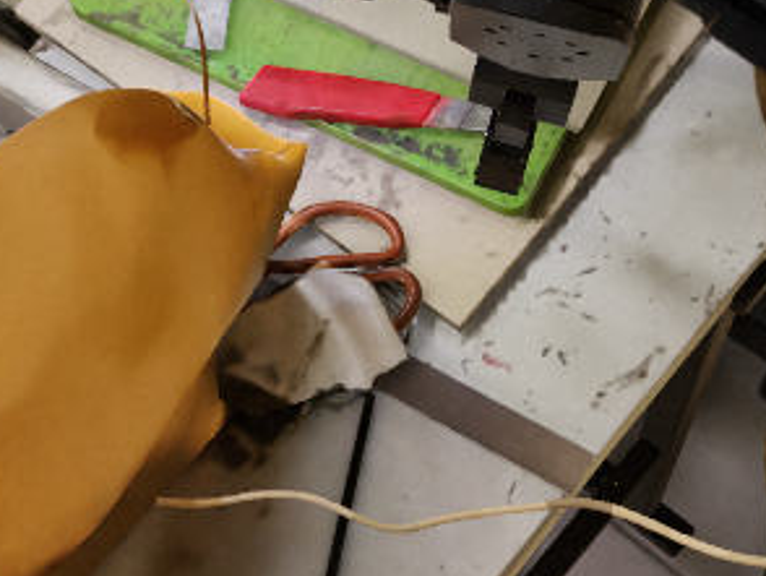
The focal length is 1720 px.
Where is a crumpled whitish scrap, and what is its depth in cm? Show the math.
Location: (303, 350)
Opposite edges: (216, 358), (390, 318)
Apparent span = √((390 - 216)² + (358 - 318)²) = 179 px
Real span ≈ 11.4 cm
Distance = focal length × real span / apparent span = 1720 × 11.4 / 179 = 109.5 cm
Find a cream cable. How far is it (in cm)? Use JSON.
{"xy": [717, 551], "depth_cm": 80.1}
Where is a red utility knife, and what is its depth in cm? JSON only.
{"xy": [285, 92], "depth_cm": 111.3}
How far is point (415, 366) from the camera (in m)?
1.10
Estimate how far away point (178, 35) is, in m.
1.15
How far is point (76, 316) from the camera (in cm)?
87.5
